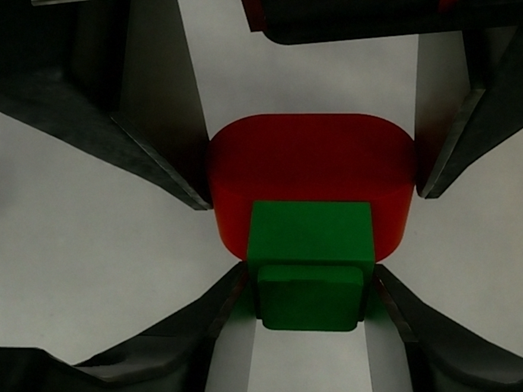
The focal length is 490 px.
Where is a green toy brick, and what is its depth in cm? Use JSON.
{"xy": [329, 242], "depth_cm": 12.4}
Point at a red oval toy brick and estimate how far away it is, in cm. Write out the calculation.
Location: (338, 151)
Edges: (208, 185), (414, 188)
Size in the image = √((414 - 208)² + (188 - 185)²) = 206 px
Physical size ≈ 5.8 cm
Depth = focal length × physical size / size in the image = 490 × 5.8 / 206 = 13.8 cm
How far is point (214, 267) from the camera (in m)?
0.24
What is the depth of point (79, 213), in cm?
22.7
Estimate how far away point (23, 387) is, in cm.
3.7
